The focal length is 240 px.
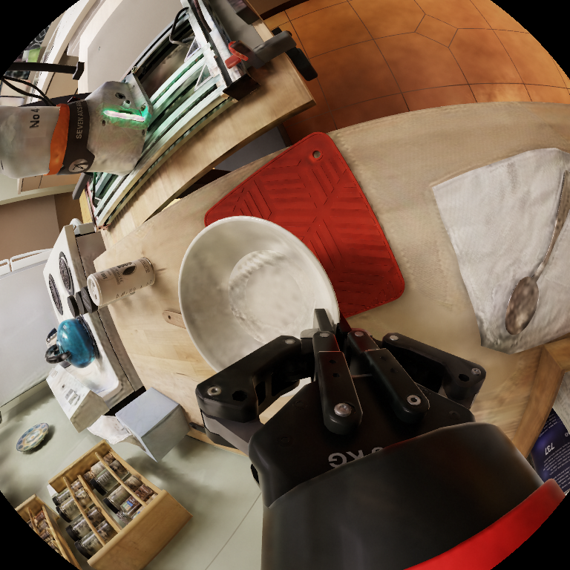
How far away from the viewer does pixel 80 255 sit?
1.977ft

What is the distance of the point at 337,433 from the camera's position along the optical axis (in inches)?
2.44

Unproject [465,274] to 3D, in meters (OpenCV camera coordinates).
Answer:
(0.171, -0.010, 0.185)

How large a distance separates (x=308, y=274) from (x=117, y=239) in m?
0.536

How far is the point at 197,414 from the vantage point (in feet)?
1.561

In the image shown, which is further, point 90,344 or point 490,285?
point 90,344

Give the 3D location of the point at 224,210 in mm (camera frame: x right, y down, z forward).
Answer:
(-72, -89, 274)

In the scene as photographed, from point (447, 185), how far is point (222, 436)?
246 mm

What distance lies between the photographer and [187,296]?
206 millimetres

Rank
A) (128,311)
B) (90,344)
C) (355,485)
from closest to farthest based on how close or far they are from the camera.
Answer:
(355,485)
(128,311)
(90,344)

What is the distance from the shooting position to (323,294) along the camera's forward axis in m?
0.170

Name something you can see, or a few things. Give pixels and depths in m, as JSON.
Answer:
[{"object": "white shaker canister", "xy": [133, 279], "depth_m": 0.333}, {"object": "blue tissue box", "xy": [144, 414], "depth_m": 0.442}, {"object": "blue kettle", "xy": [82, 357], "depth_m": 0.615}, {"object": "white tissue", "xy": [106, 430], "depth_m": 0.397}, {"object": "wooden condiment tray", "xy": [547, 364], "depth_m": 0.146}, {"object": "metal spoon", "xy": [529, 292], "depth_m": 0.157}]

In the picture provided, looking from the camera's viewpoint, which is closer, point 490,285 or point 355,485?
point 355,485

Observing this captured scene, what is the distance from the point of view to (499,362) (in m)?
0.192

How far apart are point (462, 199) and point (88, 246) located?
0.955 meters

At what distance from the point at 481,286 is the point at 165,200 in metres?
0.481

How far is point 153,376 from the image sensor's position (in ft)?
1.672

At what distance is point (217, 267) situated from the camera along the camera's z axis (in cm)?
21.1
